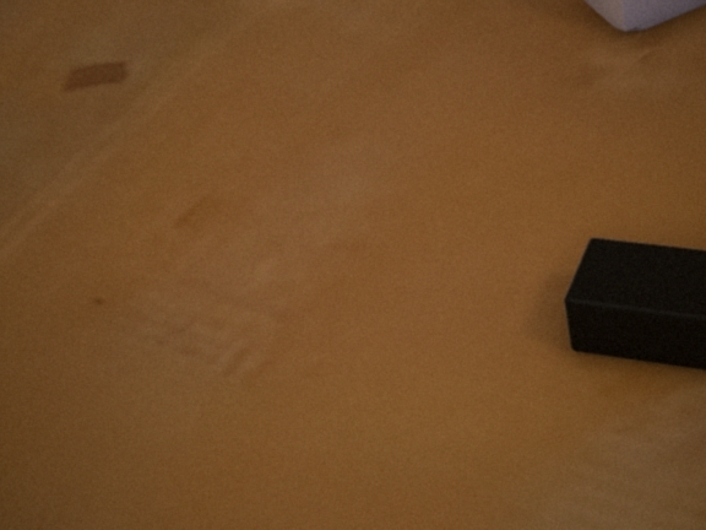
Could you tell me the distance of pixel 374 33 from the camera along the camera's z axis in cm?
55.3

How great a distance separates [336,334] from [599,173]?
0.097m

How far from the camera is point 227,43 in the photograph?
22.32 inches

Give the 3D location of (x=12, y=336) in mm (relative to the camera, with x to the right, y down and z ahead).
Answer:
(-101, 21, 467)

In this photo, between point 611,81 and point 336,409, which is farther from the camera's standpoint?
point 611,81

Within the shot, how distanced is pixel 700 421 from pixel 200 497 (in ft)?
0.421

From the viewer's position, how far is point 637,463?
0.385 meters

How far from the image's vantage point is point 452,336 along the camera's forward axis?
43.1 centimetres

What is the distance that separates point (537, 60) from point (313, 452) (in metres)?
0.177

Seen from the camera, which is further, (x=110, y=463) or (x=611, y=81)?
(x=611, y=81)

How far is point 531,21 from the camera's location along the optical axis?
54.0cm

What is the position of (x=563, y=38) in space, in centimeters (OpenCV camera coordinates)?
(7.1, -7.6, 52.8)

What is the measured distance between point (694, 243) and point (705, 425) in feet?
0.225

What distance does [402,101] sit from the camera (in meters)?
0.519

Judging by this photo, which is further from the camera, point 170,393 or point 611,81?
point 611,81

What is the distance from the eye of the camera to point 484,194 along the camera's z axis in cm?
47.4

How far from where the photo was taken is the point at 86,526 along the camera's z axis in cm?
40.5

